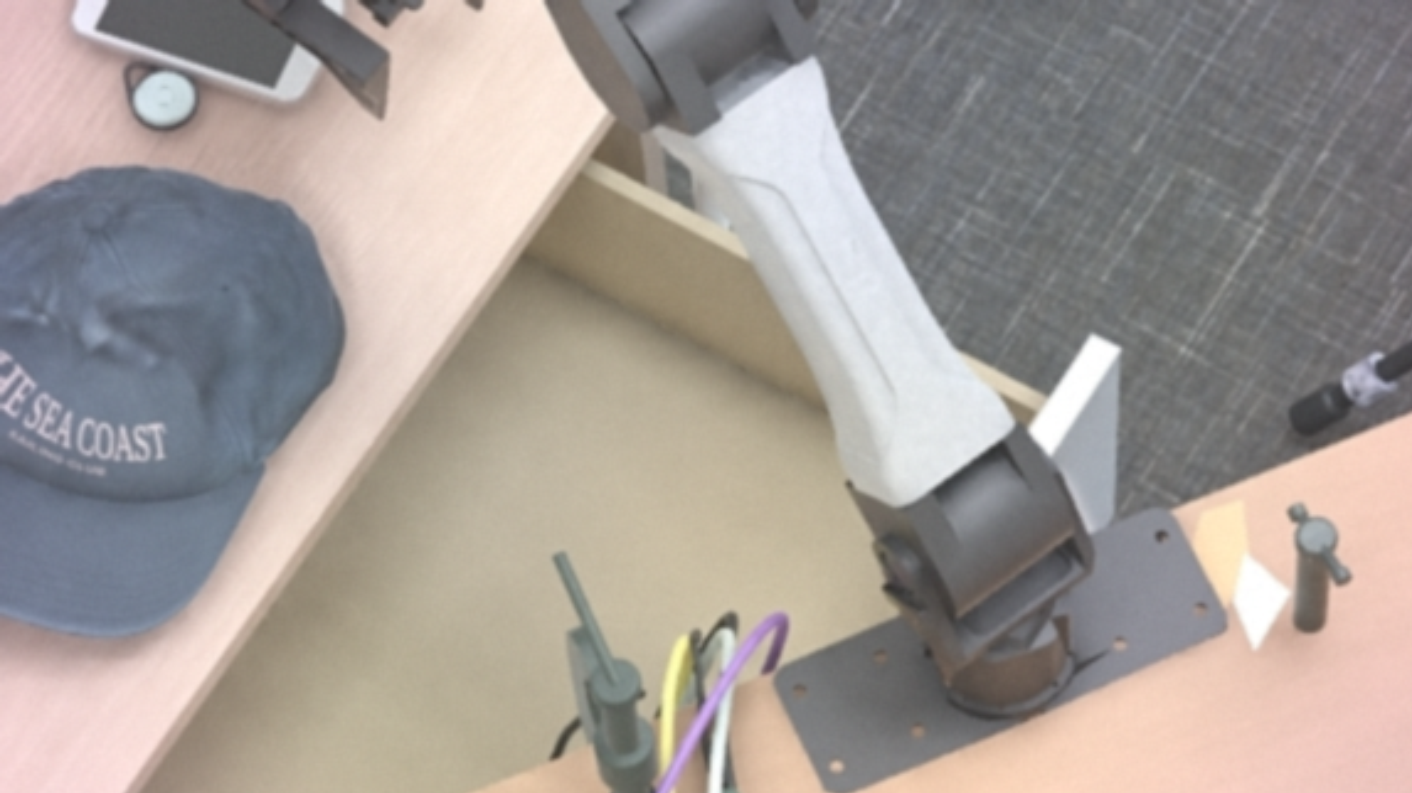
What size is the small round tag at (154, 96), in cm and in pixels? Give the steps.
Physical span ≈ 3.6 cm
Opposite edges: (126, 96), (199, 96)
Apparent span = 199 - 126 = 73 px
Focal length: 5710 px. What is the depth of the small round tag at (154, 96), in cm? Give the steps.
Distance = focal length · physical span / apparent span = 5710 · 3.6 / 73 = 281.6 cm
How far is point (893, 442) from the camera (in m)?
2.422
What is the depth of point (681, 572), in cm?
289.6
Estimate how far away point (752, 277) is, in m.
2.843
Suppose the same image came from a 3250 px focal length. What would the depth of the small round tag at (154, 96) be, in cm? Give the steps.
Distance = focal length · physical span / apparent span = 3250 · 3.6 / 73 = 160.3 cm
